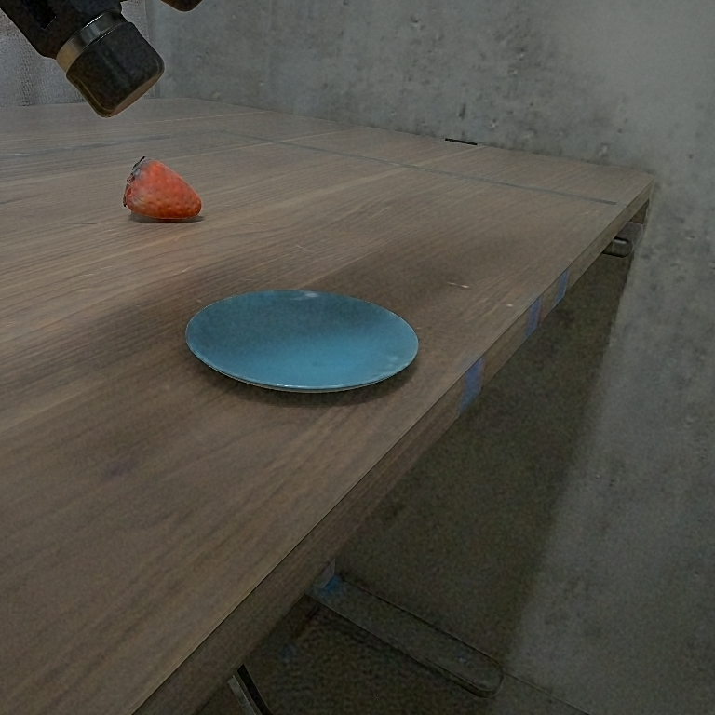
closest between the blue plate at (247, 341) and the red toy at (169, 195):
blue plate
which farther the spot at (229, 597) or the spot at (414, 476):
spot at (414, 476)
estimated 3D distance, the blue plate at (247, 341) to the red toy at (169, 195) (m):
0.192
